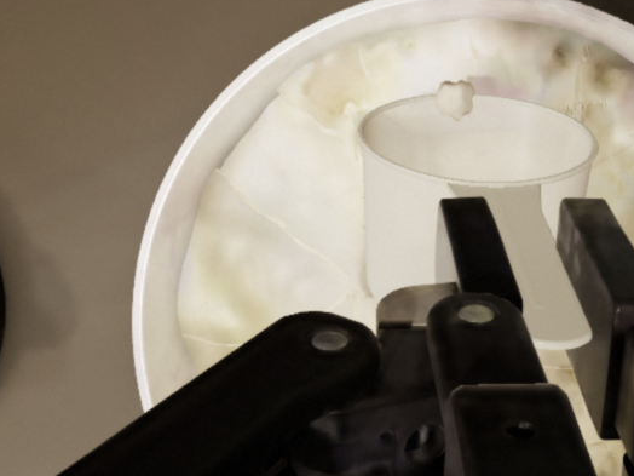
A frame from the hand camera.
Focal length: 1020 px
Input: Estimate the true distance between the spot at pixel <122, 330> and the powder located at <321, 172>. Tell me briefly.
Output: That's roughly 10.5 cm.
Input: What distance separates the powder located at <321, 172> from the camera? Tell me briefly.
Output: Depth: 27.2 cm.
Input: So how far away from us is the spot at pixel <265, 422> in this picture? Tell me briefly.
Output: Around 10.6 cm.
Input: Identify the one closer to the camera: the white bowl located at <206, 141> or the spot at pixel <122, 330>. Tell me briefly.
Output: The white bowl located at <206, 141>.
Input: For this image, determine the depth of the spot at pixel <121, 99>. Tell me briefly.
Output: The spot at pixel <121, 99> sits about 33.7 cm away.
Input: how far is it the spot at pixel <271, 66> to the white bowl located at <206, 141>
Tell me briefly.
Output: 2.6 cm or so.
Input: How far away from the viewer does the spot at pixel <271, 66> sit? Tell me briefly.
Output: 25.2 cm, roughly.
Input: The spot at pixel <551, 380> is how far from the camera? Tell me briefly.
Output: It's roughly 25.5 cm from the lens.
